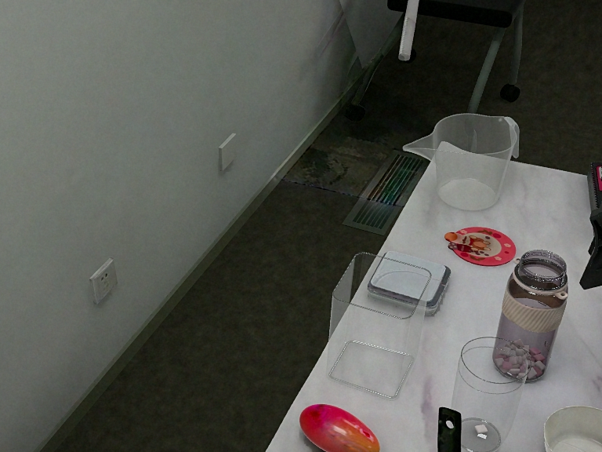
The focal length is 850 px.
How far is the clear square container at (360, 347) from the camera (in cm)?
126.6
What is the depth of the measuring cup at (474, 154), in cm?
154.9
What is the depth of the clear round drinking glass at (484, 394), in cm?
106.6
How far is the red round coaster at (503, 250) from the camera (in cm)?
147.8
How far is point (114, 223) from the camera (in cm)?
210.5
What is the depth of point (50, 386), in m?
2.038
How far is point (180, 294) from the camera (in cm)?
253.5
